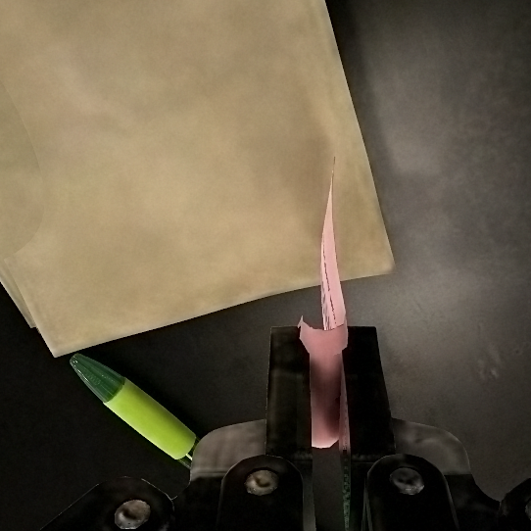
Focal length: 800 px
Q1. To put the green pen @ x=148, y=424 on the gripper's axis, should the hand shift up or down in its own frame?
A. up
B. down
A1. B

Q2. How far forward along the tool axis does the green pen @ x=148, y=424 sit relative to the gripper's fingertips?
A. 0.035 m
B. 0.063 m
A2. B

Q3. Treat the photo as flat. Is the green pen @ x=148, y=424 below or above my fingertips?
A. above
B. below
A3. B

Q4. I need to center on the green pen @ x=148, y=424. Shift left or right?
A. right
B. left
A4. B

